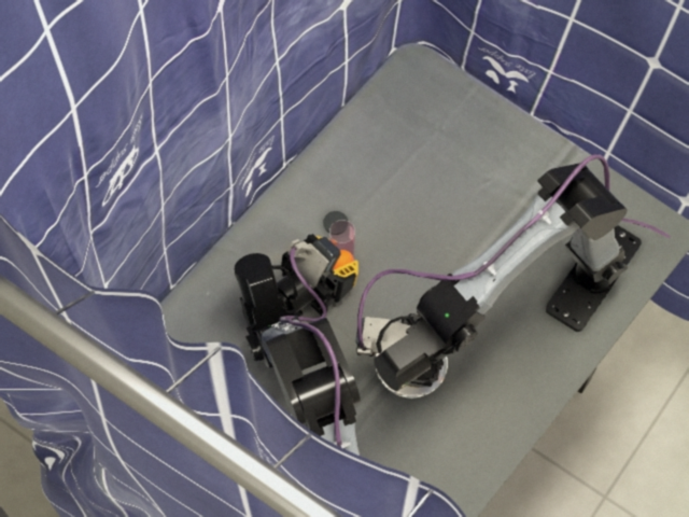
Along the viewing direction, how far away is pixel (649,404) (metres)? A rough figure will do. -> 3.0 metres
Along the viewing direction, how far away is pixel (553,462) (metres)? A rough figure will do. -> 3.0 metres
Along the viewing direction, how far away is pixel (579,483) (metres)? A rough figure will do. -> 2.9 metres
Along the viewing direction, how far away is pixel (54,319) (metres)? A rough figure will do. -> 1.0 metres
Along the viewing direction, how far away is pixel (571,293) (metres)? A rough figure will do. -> 2.3 metres
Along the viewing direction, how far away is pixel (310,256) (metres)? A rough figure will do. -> 2.2 metres
